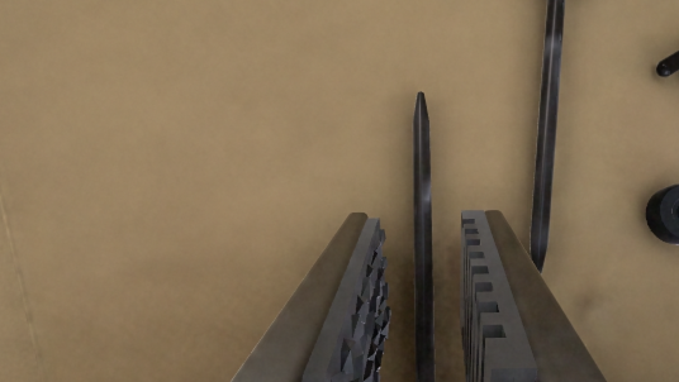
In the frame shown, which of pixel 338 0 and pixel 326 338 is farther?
pixel 338 0

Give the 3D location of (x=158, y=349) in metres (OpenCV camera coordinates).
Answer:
(-0.043, 0.042, 0.115)

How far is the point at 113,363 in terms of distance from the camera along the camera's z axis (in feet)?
0.385

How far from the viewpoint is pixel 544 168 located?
0.296ft

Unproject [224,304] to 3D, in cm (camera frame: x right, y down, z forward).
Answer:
(-2.6, 3.1, 11.2)

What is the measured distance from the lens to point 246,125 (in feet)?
0.399

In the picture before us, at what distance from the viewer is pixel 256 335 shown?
108mm

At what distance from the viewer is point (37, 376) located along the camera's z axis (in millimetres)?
175

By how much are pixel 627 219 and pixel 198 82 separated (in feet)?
0.412

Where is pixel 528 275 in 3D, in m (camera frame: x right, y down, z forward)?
(0.024, 0.010, 0.042)

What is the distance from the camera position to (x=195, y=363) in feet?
0.364

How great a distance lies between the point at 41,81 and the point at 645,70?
0.566 feet

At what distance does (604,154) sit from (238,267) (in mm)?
103

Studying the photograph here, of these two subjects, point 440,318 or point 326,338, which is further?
point 440,318

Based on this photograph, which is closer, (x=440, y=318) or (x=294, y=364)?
(x=294, y=364)

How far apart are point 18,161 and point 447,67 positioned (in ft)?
0.403

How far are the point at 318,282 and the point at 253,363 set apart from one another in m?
0.014

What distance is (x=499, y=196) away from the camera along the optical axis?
0.317ft

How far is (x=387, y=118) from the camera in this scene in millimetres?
110

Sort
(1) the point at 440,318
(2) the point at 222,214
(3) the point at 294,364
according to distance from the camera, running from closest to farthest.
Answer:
(3) the point at 294,364 → (1) the point at 440,318 → (2) the point at 222,214

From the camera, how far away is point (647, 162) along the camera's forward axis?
87 millimetres

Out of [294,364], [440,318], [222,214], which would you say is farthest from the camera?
[222,214]

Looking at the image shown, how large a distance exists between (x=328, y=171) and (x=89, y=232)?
2.62 inches
